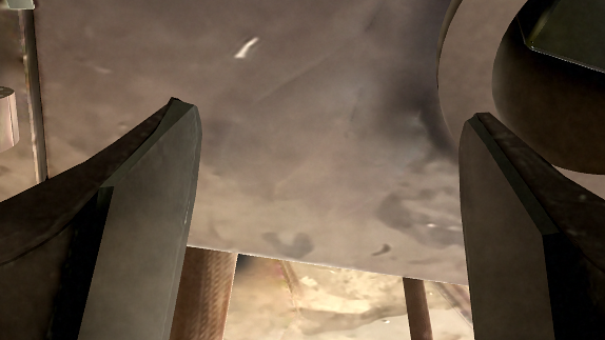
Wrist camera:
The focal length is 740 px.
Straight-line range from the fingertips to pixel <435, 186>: 18.3 centimeters.
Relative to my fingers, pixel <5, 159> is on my left.
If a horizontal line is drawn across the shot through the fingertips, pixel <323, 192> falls below it.
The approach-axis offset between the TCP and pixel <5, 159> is 7.1 centimeters.
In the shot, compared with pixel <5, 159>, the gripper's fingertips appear higher.
